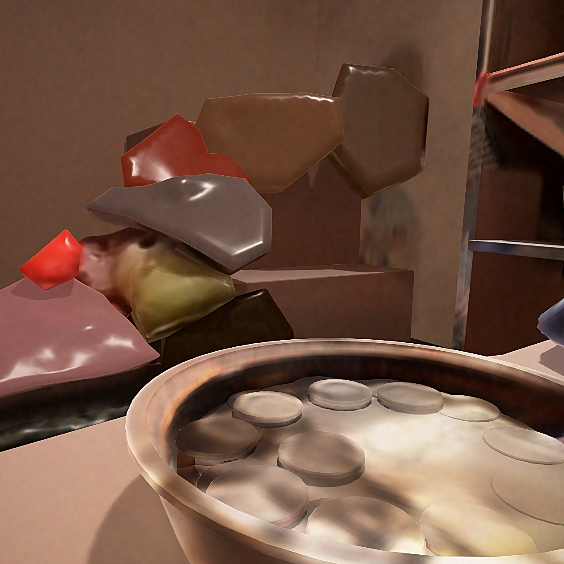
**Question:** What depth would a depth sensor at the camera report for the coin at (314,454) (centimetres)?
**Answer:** ~12.9 cm.

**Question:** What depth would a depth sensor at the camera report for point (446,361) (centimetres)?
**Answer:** ~19.8 cm.

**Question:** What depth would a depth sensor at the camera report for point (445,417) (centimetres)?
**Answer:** ~16.3 cm.

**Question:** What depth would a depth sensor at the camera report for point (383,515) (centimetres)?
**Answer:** ~10.3 cm.

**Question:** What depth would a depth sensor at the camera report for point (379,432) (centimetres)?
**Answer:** ~15.1 cm.

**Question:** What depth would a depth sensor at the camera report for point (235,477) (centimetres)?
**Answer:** ~11.7 cm.

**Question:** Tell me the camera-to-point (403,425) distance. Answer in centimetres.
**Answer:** ~15.7 cm.

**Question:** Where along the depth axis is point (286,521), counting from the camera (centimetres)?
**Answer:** ~10.1 cm.

